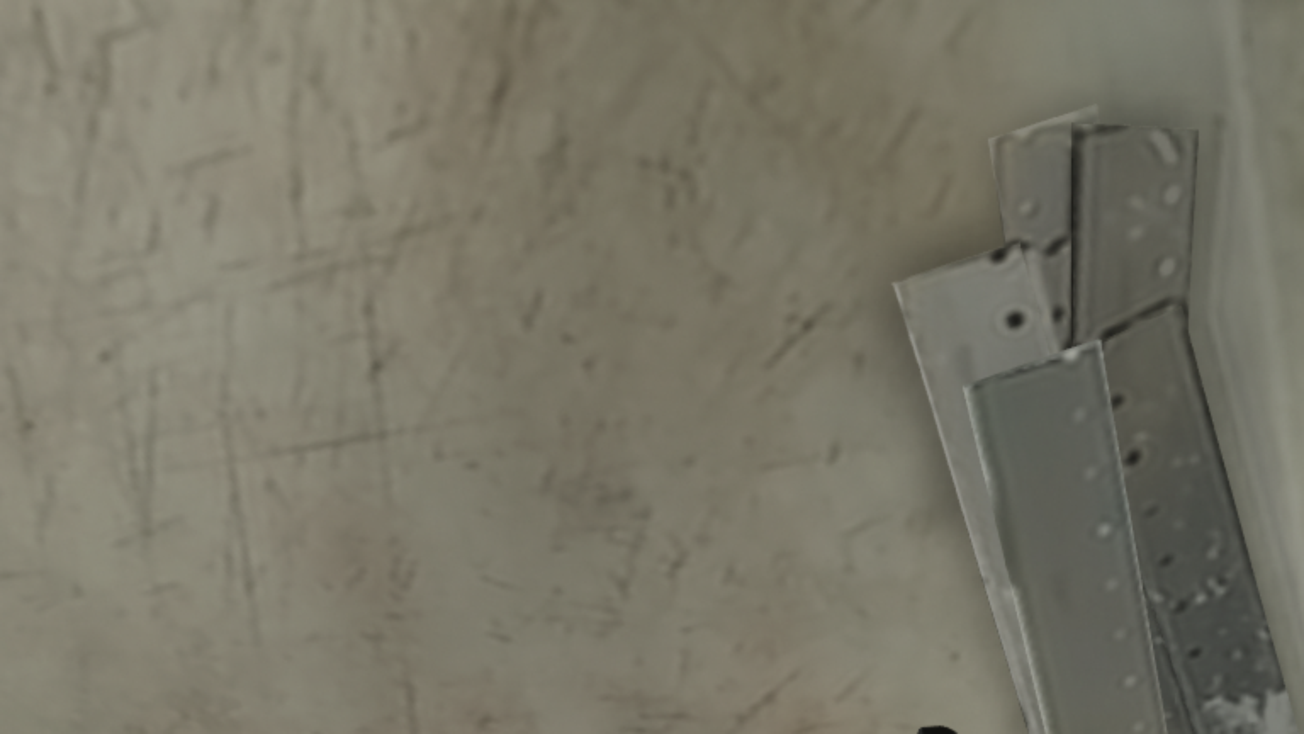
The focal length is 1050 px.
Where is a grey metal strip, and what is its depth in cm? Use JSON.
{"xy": [1046, 473], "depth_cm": 11.7}
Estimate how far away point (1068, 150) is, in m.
0.106
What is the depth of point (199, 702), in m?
0.136
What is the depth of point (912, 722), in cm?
13.9
